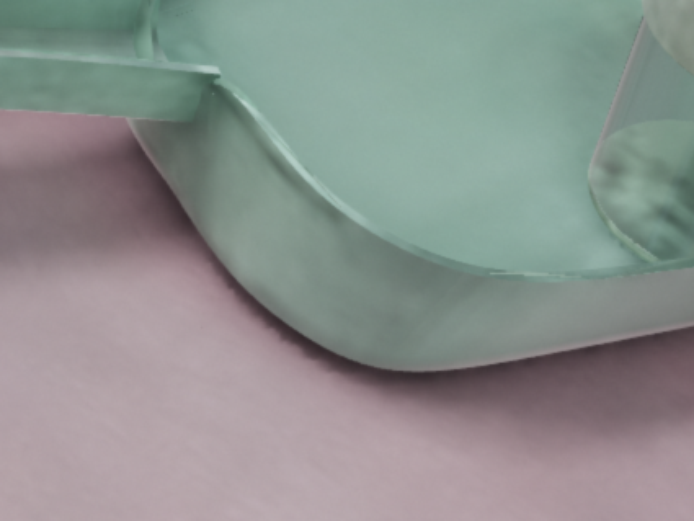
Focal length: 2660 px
- Under 0.5 m from the camera, point (216, 469)? Return a boolean.
= True
- Under 0.66 m from the camera, point (162, 236)? Return a boolean.
= True
- Under 0.28 m from the camera, point (449, 319)? Return a boolean.
= False
